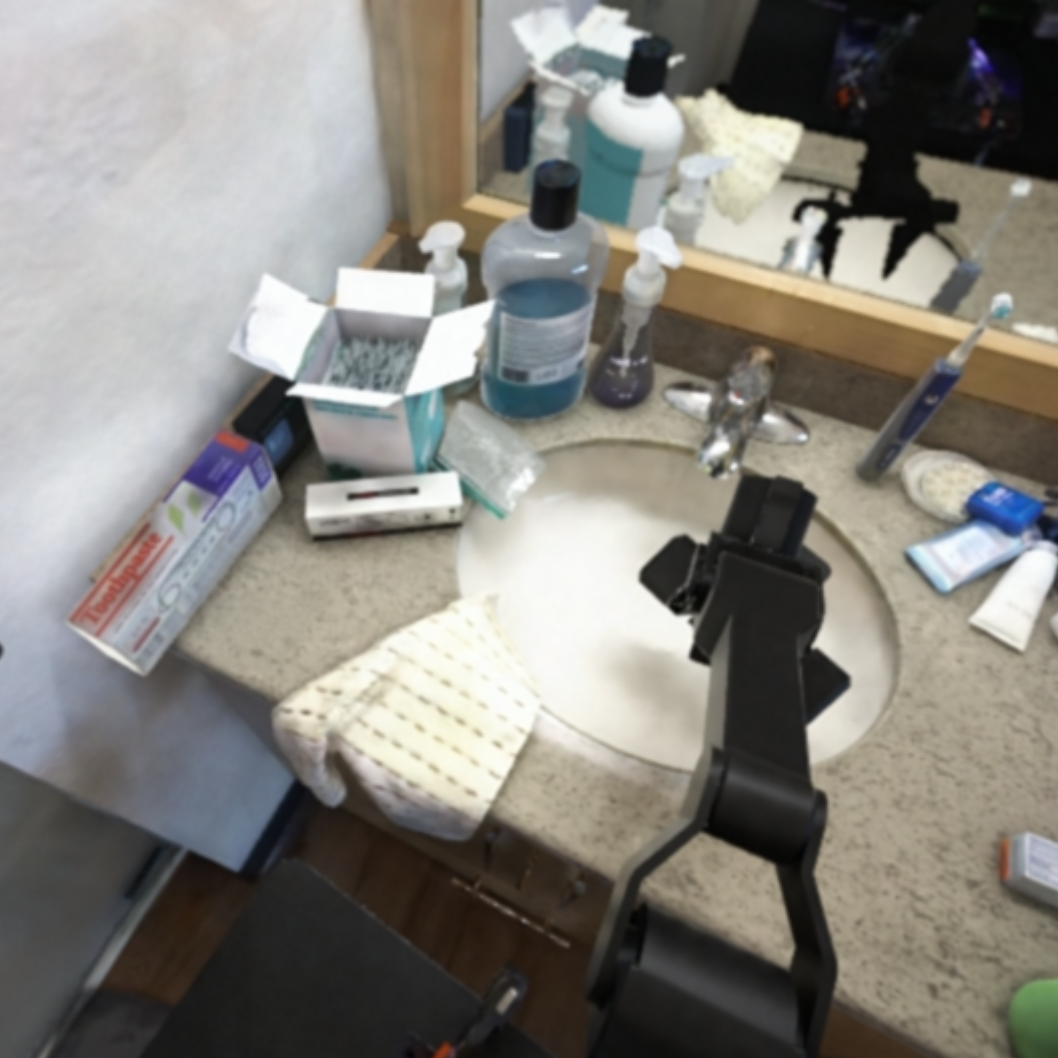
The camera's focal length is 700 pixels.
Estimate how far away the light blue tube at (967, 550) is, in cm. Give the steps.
Physical size: about 9.0 cm
Opposite edges: (924, 572), (1007, 531)
Apparent size = sqrt((1007 - 924)^2 + (572 - 531)^2) = 93 px
Distance = focal length * physical size / apparent size = 700 * 9.0 / 93 = 67.7 cm
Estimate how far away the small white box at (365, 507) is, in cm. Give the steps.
Physical size: about 15.2 cm
Opposite edges: (306, 514), (460, 498)
Apparent size = sqrt((460 - 306)^2 + (514 - 498)^2) = 155 px
Distance = focal length * physical size / apparent size = 700 * 15.2 / 155 = 68.6 cm
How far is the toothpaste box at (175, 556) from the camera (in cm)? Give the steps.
Physical size: about 22.8 cm
Opposite edges: (102, 650), (262, 446)
Apparent size = sqrt((262 - 102)^2 + (650 - 446)^2) = 259 px
Distance = focal length * physical size / apparent size = 700 * 22.8 / 259 = 61.6 cm
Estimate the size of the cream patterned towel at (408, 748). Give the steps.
Physical size: about 24.2 cm
Opposite edges: (322, 801), (532, 673)
Apparent size = sqrt((532 - 322)^2 + (801 - 673)^2) = 246 px
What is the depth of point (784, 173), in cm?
62.9
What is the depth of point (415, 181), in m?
0.80
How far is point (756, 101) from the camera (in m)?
0.60
